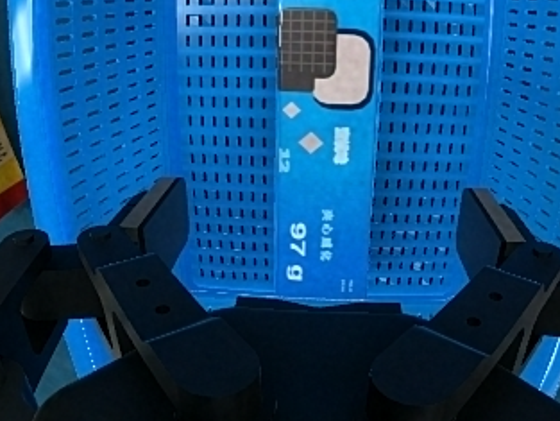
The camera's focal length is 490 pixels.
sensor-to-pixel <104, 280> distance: 0.085 m
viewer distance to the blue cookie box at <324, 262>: 0.272 m
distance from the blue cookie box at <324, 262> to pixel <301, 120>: 0.082 m
